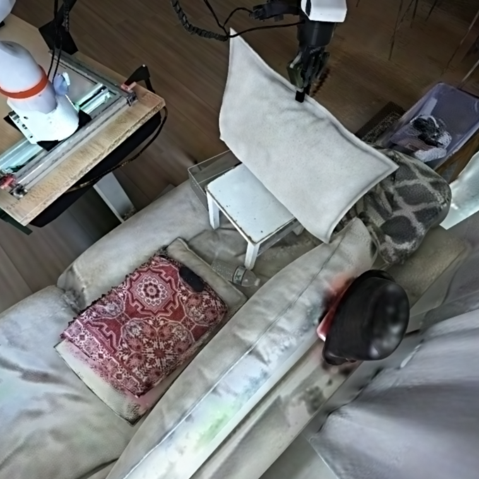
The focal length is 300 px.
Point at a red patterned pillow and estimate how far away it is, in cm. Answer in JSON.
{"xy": [154, 315], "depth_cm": 98.7}
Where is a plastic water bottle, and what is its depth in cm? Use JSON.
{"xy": [238, 273], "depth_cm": 110.8}
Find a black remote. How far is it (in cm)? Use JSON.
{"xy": [185, 271], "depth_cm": 104.1}
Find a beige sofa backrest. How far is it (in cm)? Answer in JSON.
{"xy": [257, 341], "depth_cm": 73.2}
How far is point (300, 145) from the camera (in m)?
0.743
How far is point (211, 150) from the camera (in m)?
1.914
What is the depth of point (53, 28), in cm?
106.0
